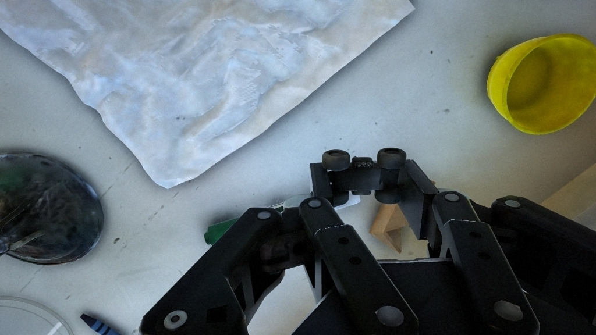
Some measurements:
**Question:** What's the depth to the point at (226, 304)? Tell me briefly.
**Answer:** The camera is 8.4 cm from the point at (226, 304).

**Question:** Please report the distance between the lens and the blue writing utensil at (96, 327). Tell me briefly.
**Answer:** 30.3 cm.

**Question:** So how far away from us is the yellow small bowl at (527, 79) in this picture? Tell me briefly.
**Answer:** Estimated at 24.5 cm.

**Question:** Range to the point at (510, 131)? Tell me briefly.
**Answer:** That's 26.3 cm.

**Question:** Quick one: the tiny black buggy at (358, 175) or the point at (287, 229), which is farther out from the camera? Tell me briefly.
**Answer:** Farther: the tiny black buggy at (358, 175)

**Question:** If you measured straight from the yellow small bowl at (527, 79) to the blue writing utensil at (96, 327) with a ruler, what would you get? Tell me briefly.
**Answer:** It's about 39.2 cm.

